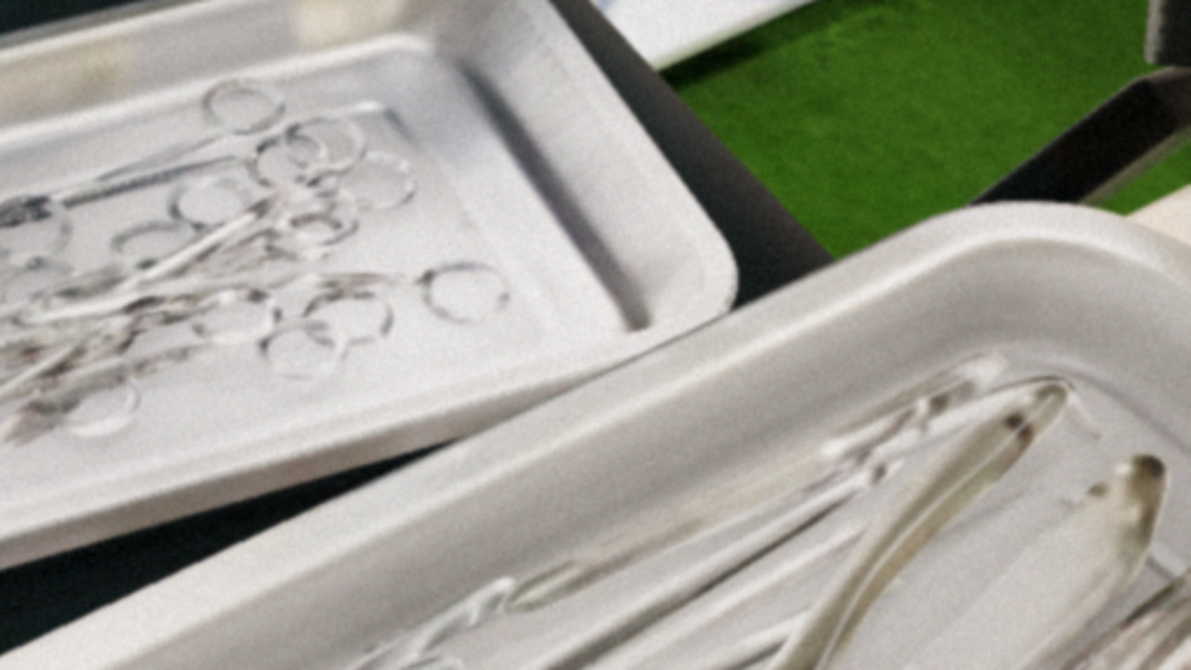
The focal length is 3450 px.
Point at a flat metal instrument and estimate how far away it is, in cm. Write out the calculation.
Location: (986, 633)
Edge pixels: (997, 580), (1064, 651)
Size in pixels = √((1064 − 997)² + (651 − 580)²) = 98 px
Actual size ≈ 1.9 cm
Distance = focal length × actual size ÷ size in pixels = 3450 × 1.9 ÷ 98 = 66.9 cm
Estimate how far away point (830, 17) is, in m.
2.073
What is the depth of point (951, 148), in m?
1.976
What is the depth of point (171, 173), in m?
1.099
